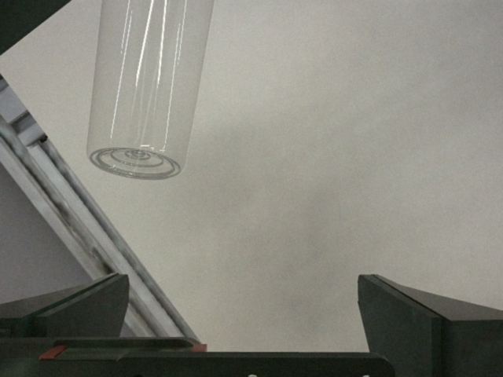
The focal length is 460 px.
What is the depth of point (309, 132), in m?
0.288
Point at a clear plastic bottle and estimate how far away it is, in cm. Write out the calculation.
Pixel: (136, 57)
Endpoints: (93, 81), (198, 92)
Size in the image = √((198 − 93)² + (92 − 81)²) = 106 px
Physical size ≈ 5.5 cm
Distance = focal length × physical size / size in the image = 460 × 5.5 / 106 = 23.9 cm
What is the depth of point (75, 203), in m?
0.339
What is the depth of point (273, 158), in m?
0.295
